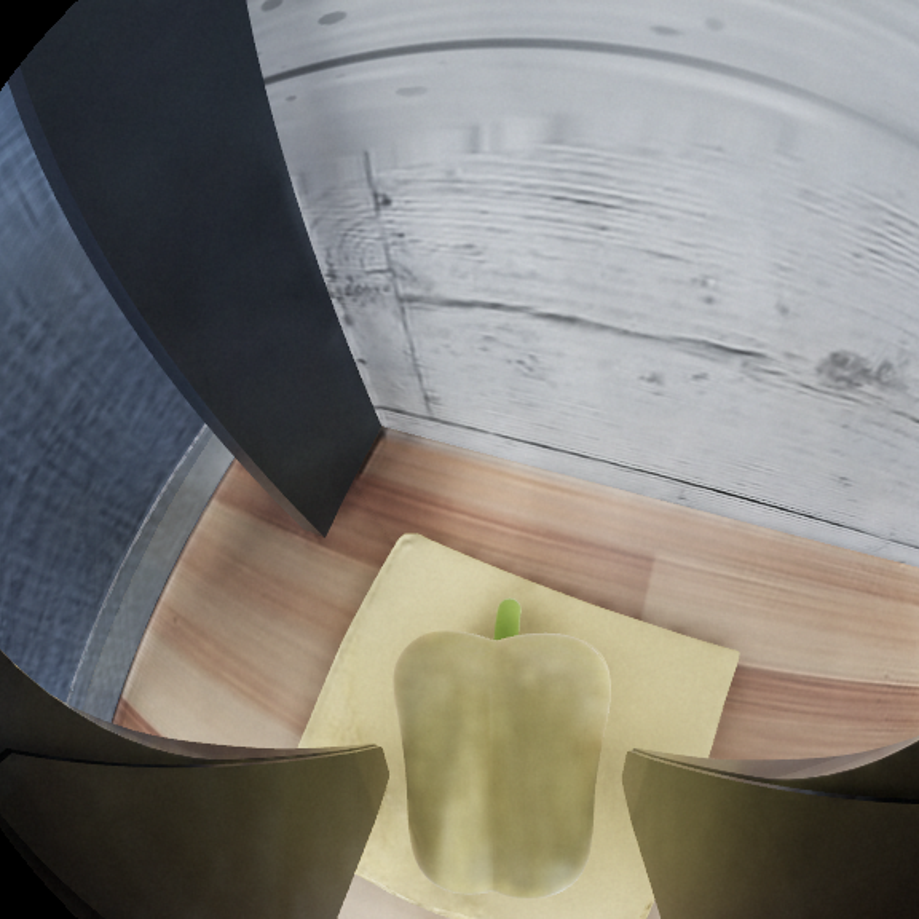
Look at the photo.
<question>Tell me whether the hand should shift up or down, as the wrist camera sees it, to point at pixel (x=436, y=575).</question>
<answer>up</answer>
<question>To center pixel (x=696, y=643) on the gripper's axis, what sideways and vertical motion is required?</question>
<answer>2.1 inches to the right, 0.6 inches up</answer>
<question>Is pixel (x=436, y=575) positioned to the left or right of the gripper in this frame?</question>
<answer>left</answer>
